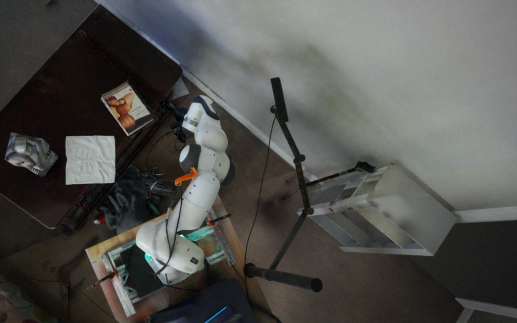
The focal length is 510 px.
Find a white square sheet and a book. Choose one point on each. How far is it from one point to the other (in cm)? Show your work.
White square sheet: pixel (94, 161), depth ≈ 218.9 cm
Book: pixel (120, 98), depth ≈ 219.7 cm
Offset in the image plane ≈ 29.8 cm
Depth offset = 219.7 - 218.9 = 0.8 cm
Straight-line distance = √(offset in the image plane² + depth offset²) = √(29.8² + 0.8²) = 29.8 cm
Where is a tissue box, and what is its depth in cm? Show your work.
Location: (20, 153)
Edge pixels: (7, 147), (46, 155)
Size in pixels = √((46 - 7)² + (155 - 147)²) = 40 px
Real size ≈ 15.6 cm
Depth = focal length × real size / size in pixels = 510 × 15.6 / 40 = 198.9 cm
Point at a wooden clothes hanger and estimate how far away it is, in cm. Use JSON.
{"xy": [61, 272], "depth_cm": 281.4}
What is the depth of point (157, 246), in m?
1.752
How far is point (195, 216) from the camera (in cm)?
174.9
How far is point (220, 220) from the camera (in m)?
2.176
